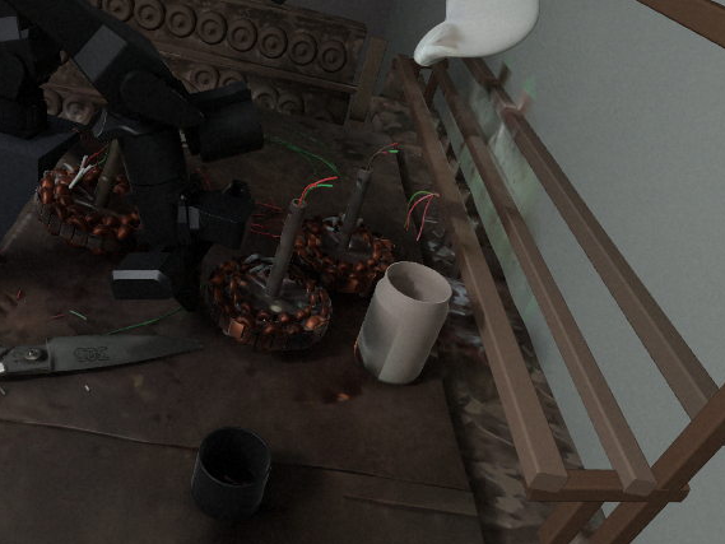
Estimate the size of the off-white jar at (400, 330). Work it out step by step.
Physical size ≈ 12.7 cm
Opposite edges: (382, 380), (424, 266)
Apparent size = sqrt((424 - 382)^2 + (380 - 266)^2) = 121 px
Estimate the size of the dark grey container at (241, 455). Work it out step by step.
Physical size ≈ 7.2 cm
Opposite edges: (219, 520), (242, 428)
Apparent size = sqrt((242 - 219)^2 + (520 - 428)^2) = 95 px
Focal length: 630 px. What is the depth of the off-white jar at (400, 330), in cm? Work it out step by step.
Distance from the camera = focal length * physical size / apparent size = 630 * 12.7 / 121 = 66.1 cm
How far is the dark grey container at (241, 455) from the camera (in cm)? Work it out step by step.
Distance from the camera = focal length * physical size / apparent size = 630 * 7.2 / 95 = 47.7 cm
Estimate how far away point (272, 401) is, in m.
0.606
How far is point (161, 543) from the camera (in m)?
0.464
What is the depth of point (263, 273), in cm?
70.1
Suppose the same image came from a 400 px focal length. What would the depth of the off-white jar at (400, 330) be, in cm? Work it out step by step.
Distance from the camera = focal length * physical size / apparent size = 400 * 12.7 / 121 = 42.0 cm
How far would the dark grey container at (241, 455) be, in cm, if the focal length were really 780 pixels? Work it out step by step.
Distance from the camera = focal length * physical size / apparent size = 780 * 7.2 / 95 = 59.1 cm
